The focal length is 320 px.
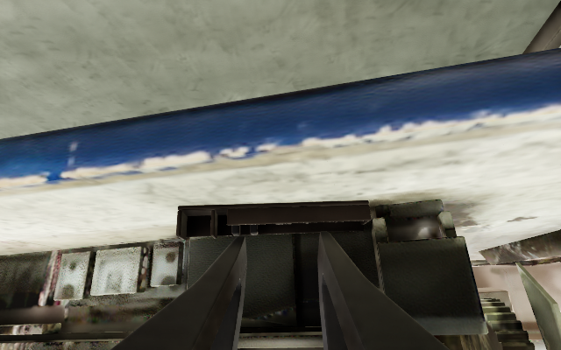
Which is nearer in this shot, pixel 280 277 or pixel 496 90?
pixel 496 90

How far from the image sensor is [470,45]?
17.5cm

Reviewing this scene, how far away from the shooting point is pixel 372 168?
0.082 m

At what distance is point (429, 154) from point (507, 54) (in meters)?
0.157

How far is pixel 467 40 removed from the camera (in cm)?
17.1

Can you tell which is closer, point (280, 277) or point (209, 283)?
point (209, 283)

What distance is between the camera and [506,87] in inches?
2.43

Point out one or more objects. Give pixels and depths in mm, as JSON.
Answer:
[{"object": "small black component", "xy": [275, 221], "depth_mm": 104}]

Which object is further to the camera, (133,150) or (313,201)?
(313,201)

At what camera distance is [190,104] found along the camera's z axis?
8.45 inches

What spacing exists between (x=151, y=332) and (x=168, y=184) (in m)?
0.037

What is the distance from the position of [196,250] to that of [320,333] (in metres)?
0.061

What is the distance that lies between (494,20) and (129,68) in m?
0.194

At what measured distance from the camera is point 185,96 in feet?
0.677

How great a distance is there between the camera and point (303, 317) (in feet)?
0.436

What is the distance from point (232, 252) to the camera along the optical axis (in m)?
0.099

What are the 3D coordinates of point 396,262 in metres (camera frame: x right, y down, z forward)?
(0.036, 0.027, 0.100)

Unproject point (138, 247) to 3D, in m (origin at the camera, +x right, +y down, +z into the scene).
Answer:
(-0.070, 0.036, 0.157)
